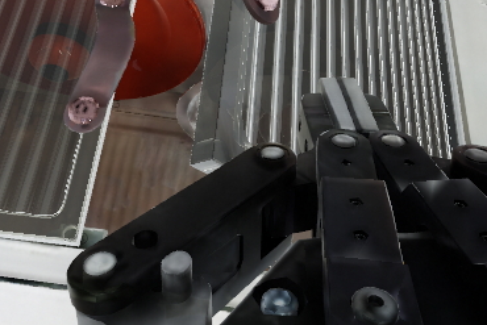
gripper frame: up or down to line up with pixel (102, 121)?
down
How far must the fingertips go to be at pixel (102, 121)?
about 13.7 centimeters
